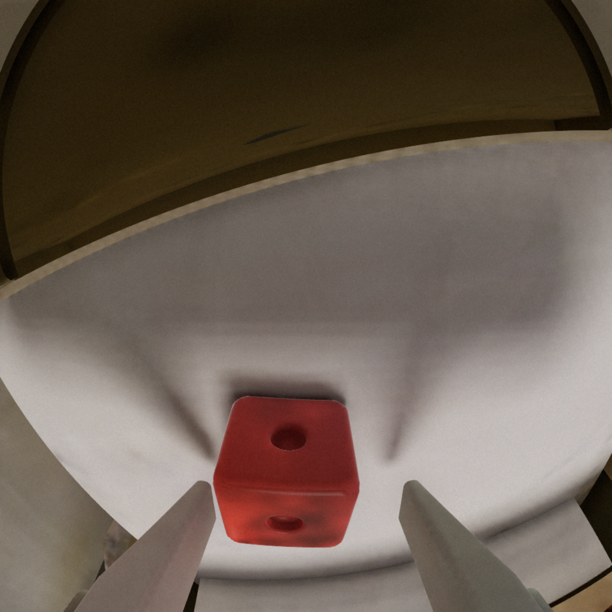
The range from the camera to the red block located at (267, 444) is 7.0 cm.
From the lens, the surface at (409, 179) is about 6.6 cm away.
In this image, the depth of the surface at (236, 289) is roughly 7.7 cm.
